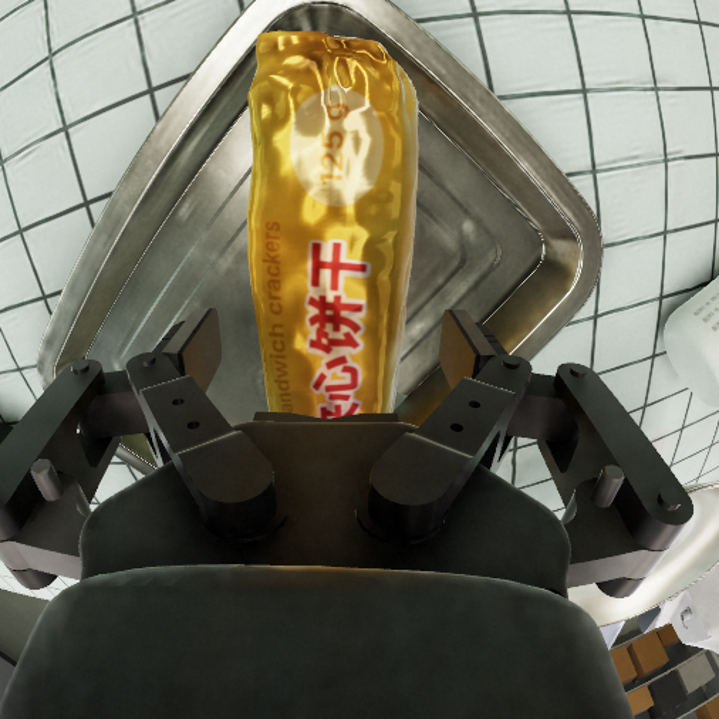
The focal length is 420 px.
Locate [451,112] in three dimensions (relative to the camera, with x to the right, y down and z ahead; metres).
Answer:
(0.035, -0.088, 0.132)

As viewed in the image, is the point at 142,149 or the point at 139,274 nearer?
the point at 142,149

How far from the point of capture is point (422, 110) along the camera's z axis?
140 mm

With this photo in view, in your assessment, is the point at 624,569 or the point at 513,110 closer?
the point at 624,569

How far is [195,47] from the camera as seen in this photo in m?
0.123

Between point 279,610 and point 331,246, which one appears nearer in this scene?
point 279,610

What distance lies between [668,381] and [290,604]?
277 mm

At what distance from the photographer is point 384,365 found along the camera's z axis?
14.2 centimetres

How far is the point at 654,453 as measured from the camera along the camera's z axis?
0.073 m

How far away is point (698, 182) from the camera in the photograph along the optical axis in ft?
0.516

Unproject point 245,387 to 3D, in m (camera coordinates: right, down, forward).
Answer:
(-0.055, 0.014, 0.198)

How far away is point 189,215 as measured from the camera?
6.16 inches

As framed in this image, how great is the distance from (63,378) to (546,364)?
206 millimetres

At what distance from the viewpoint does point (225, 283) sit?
17.2 centimetres

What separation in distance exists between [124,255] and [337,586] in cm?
16.8

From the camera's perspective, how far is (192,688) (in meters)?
0.019

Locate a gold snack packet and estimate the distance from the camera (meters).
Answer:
(316,196), 0.110 meters

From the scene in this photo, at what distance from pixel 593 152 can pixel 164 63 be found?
189mm
